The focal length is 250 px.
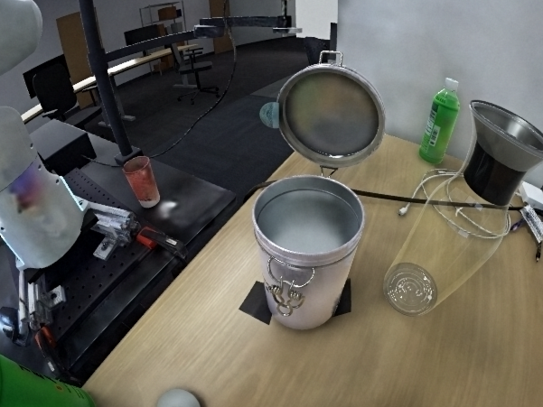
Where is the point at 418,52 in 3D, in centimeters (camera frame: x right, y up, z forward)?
(36.7, 37.7, 46.5)

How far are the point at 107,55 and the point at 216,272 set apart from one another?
0.515 meters

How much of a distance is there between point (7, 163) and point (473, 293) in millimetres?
671

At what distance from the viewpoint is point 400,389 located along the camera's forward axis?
0.644 ft

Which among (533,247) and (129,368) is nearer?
(129,368)

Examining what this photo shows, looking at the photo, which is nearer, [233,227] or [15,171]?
[15,171]

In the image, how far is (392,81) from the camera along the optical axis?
55.4 cm

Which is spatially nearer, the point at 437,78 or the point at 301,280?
the point at 301,280

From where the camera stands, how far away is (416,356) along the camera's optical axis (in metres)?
0.223

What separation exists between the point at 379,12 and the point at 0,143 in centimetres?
77.9

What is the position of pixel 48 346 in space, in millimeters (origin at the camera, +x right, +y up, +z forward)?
(-301, -192, 197)

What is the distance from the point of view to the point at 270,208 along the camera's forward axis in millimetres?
233

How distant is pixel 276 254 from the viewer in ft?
0.564

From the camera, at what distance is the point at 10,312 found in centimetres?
22.8

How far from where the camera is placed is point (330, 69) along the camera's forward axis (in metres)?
0.163

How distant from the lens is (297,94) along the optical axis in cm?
20.0

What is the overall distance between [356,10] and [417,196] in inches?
19.23
